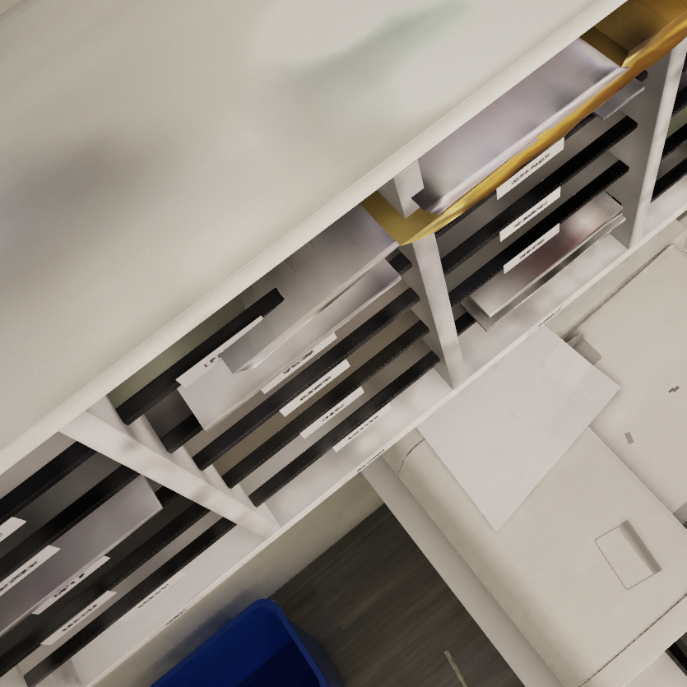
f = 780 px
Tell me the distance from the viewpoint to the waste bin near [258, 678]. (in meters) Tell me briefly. Somewhere near 2.09 m.
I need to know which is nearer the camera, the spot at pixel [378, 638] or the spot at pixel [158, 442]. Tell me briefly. Going with the spot at pixel [158, 442].
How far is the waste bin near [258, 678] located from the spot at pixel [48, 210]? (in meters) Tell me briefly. About 1.87 m, straight-line.
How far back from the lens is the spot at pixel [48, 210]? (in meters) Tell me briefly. 0.48 m or so.
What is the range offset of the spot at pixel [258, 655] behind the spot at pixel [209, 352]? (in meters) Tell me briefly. That's about 1.52 m.
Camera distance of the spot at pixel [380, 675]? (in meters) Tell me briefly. I'd say 2.03 m.
